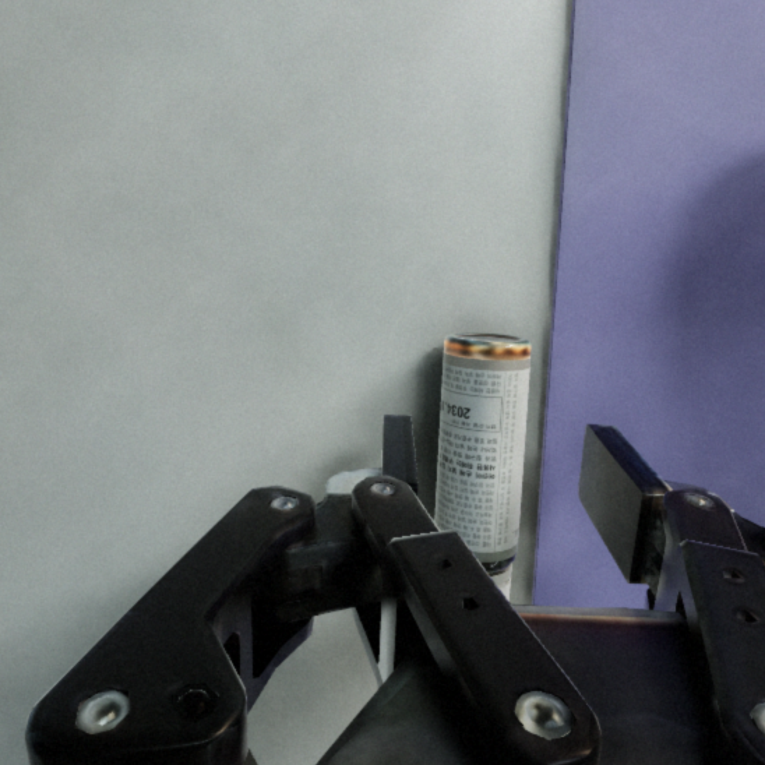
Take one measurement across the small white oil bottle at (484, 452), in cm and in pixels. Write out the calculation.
True span ≈ 2.3 cm
Endpoints: (438, 450), (523, 455)
Apparent span = √((523 − 438)² + (455 − 450)²) = 85 px
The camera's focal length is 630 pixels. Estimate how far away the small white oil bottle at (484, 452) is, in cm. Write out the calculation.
Distance from the camera = focal length × true span / apparent span = 630 × 2.3 / 85 = 17.0 cm
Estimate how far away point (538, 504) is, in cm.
19.3
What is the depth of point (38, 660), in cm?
20.0
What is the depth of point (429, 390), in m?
0.190
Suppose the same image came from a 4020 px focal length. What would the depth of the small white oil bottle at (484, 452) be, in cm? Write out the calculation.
Distance from the camera = focal length × true span / apparent span = 4020 × 2.3 / 85 = 108.8 cm
